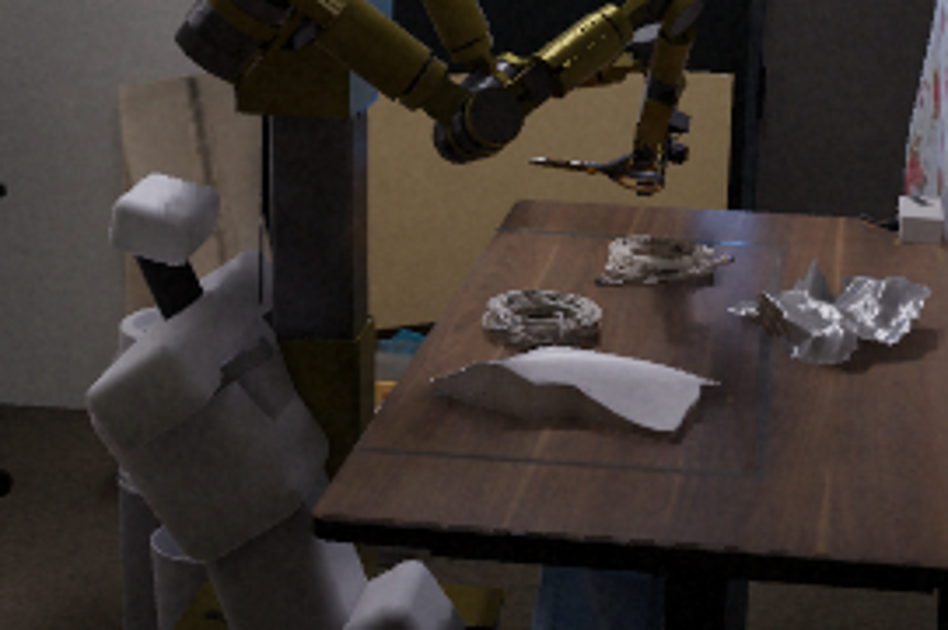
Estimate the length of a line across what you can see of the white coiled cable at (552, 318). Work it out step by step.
True span ≈ 16.2 cm
Opposite edges: (483, 318), (597, 318)
Span in pixels = 597 − 483 = 114 px
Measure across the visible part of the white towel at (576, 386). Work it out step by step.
True span ≈ 29.8 cm
Opposite edges: (461, 369), (696, 405)
Span in pixels = √((696 − 461)² + (405 − 369)²) = 238 px
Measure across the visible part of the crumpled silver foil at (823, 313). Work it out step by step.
True span ≈ 21.6 cm
Opposite edges: (756, 300), (908, 330)
Span in pixels = √((908 − 756)² + (330 − 300)²) = 155 px
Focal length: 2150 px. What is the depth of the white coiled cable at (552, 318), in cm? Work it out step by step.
Distance = focal length × true span ÷ span in pixels = 2150 × 16.2 ÷ 114 = 305.5 cm
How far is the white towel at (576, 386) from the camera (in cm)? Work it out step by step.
Distance = focal length × true span ÷ span in pixels = 2150 × 29.8 ÷ 238 = 269.2 cm
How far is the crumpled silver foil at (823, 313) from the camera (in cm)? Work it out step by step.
Distance = focal length × true span ÷ span in pixels = 2150 × 21.6 ÷ 155 = 299.6 cm
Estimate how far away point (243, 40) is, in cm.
267.8
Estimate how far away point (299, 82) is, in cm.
298.1
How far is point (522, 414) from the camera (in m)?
2.680
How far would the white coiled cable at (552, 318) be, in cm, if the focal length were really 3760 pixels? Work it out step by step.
Distance = focal length × true span ÷ span in pixels = 3760 × 16.2 ÷ 114 = 534.3 cm
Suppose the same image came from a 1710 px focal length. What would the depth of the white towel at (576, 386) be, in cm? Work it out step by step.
Distance = focal length × true span ÷ span in pixels = 1710 × 29.8 ÷ 238 = 214.1 cm
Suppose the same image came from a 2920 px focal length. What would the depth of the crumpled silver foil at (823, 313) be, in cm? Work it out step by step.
Distance = focal length × true span ÷ span in pixels = 2920 × 21.6 ÷ 155 = 406.9 cm
